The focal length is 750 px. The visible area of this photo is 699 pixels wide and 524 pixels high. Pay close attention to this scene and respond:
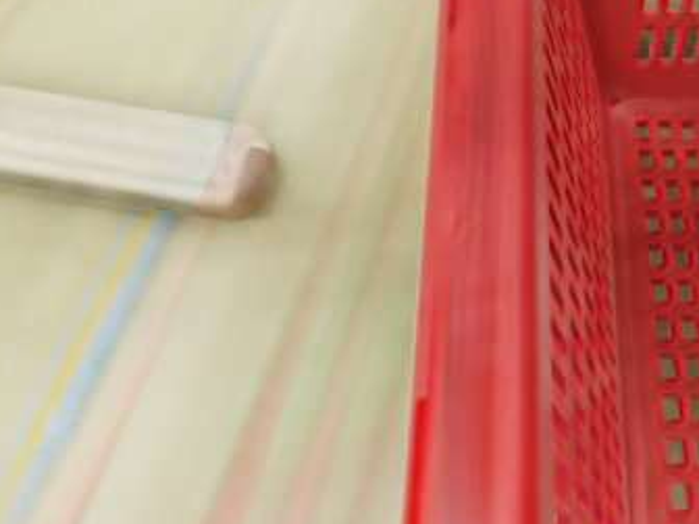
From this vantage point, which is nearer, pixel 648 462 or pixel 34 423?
pixel 648 462

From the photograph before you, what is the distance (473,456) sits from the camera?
94 mm

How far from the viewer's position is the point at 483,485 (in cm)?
9.2

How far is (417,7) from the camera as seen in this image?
0.280 m

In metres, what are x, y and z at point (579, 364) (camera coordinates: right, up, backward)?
(0.042, -0.019, -0.132)

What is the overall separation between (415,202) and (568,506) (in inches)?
5.60

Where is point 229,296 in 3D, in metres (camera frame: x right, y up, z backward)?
(-0.033, -0.011, -0.234)

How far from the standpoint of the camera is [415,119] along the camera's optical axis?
25.5 cm

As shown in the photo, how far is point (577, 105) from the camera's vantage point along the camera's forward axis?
6.96 inches

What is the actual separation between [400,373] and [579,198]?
78 millimetres

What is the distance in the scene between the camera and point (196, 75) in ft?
0.919

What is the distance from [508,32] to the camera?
0.129 metres

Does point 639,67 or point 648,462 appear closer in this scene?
point 648,462

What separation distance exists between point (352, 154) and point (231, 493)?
111mm

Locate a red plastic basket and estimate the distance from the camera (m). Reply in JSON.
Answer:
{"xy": [541, 59], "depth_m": 0.135}

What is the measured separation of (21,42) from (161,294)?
0.121m

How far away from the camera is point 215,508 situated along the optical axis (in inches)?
8.00
